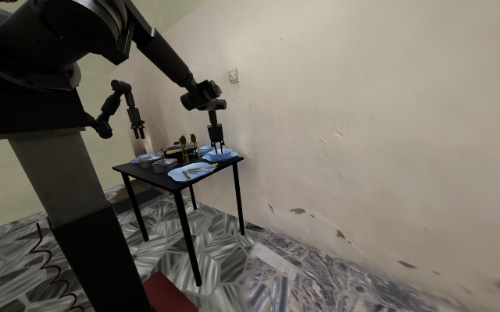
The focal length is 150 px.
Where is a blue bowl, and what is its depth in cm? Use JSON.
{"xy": [226, 151], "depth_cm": 125.4}
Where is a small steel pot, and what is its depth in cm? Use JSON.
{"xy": [164, 169], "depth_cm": 97.2}
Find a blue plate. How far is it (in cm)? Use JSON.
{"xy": [174, 175], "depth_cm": 91.4}
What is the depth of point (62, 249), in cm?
51.3
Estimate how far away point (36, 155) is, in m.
0.45
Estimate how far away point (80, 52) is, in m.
0.33
